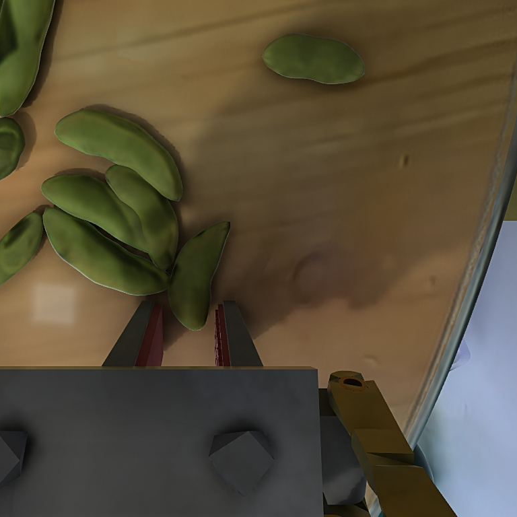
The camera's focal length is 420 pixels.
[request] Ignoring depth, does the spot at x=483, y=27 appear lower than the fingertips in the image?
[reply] no
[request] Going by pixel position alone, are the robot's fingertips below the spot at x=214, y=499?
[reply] no
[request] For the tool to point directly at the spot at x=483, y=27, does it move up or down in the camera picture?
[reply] up
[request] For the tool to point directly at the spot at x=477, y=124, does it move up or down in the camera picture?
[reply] up
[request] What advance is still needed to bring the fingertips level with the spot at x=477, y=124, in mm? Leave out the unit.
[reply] 5
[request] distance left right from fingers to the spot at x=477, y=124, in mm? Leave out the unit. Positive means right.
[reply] +99
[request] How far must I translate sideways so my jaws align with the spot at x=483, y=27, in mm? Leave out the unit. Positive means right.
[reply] +96
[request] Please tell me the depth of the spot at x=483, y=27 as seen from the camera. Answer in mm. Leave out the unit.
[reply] 135
